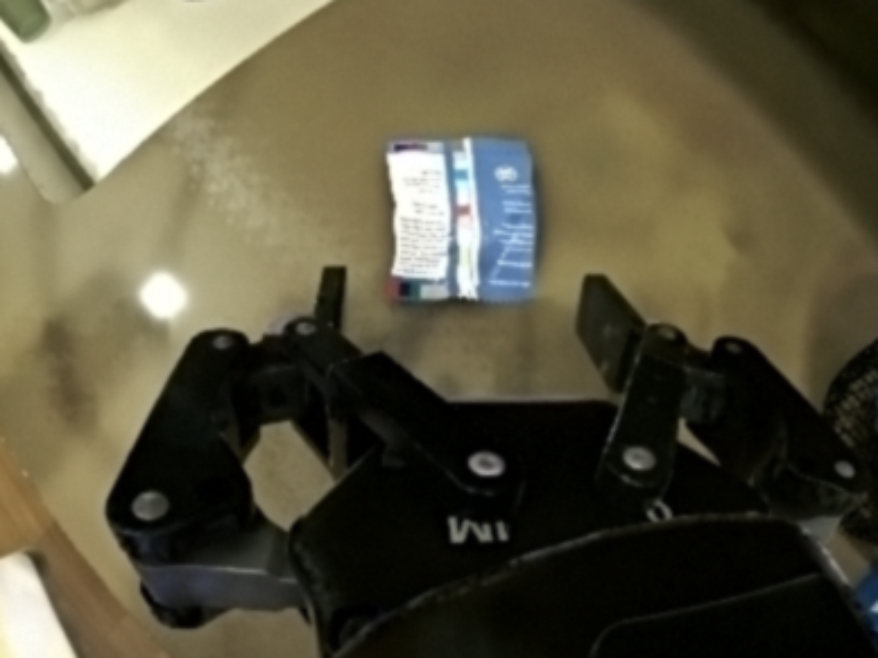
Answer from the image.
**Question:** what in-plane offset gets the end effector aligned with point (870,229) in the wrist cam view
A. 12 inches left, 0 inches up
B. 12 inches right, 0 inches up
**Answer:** B

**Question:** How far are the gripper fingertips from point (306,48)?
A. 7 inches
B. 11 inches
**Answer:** A

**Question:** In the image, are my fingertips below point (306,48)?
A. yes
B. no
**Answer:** A

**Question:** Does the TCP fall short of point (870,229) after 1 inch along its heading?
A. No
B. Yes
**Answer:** B

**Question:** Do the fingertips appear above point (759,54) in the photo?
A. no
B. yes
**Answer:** A

